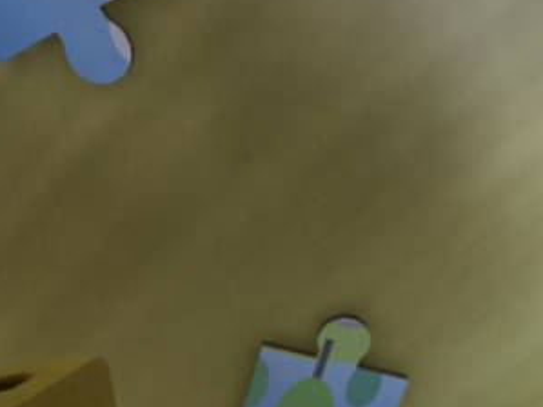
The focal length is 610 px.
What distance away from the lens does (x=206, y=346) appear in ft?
0.551

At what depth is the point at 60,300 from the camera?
166mm

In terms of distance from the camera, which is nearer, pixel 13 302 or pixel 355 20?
pixel 355 20

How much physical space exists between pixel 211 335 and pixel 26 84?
76 millimetres

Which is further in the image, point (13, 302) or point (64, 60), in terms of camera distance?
point (13, 302)

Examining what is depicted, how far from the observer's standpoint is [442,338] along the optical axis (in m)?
0.161

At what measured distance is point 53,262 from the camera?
16.2 centimetres

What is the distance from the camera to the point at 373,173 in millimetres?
144

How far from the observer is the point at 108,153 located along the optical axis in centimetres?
14.9

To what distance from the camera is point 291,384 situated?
16.7 cm

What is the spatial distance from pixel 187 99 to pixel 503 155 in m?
0.074

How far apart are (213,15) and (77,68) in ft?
0.104

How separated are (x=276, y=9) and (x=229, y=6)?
10 mm

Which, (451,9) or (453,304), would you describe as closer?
(451,9)

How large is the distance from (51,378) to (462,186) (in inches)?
4.13

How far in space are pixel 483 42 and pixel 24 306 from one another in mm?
132

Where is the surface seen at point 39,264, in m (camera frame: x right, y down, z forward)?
(-0.058, 0.015, 0.162)

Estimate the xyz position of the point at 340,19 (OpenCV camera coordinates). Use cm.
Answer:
(1.5, -4.0, 13.1)

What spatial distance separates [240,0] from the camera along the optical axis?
0.433ft

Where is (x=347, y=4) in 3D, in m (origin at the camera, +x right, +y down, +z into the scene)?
(0.016, -0.042, 0.130)

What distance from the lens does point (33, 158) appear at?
0.495 ft
